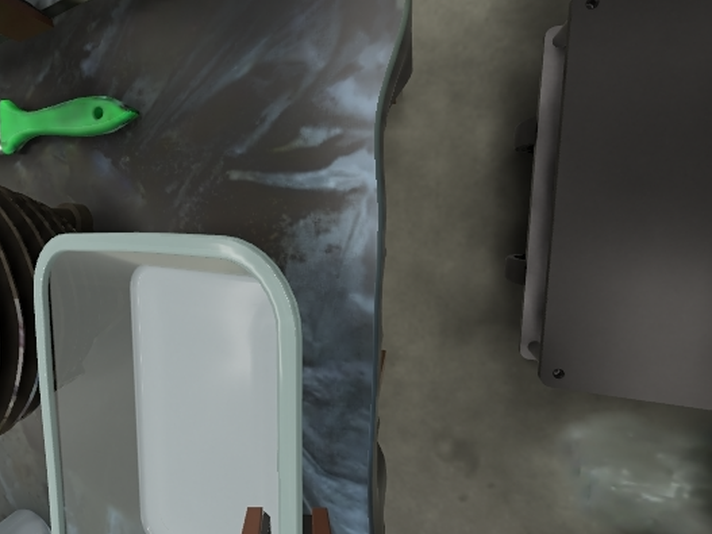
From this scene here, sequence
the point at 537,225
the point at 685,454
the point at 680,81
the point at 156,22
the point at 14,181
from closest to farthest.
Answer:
the point at 156,22
the point at 14,181
the point at 680,81
the point at 537,225
the point at 685,454

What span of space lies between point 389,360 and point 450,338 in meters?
0.155

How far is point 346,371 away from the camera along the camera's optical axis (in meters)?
0.202

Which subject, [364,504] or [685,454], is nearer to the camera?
[364,504]

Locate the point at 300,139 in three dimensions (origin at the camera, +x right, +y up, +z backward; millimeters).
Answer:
(-32, 69, -186)

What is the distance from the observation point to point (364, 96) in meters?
0.178

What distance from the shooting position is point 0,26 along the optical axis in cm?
15.5

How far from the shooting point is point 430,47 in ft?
2.653

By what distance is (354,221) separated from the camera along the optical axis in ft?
0.619

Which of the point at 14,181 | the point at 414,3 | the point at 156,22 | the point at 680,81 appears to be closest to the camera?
the point at 156,22

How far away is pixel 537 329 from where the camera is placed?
1.906 ft

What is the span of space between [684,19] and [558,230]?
24.5 centimetres

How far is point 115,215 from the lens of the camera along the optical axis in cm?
21.0

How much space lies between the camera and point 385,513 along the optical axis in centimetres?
99.7

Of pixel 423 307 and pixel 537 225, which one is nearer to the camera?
pixel 537 225

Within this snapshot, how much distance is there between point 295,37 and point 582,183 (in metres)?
0.404

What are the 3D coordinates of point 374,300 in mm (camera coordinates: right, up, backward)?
(7, -17, -194)

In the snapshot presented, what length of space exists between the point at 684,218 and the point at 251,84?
0.490 meters

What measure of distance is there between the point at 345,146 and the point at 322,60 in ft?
0.152

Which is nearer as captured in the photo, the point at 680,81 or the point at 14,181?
the point at 14,181

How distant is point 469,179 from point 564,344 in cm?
45.7

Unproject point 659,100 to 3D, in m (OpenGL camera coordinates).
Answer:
(0.320, 0.184, -0.437)

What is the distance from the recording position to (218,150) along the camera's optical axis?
19.3 centimetres
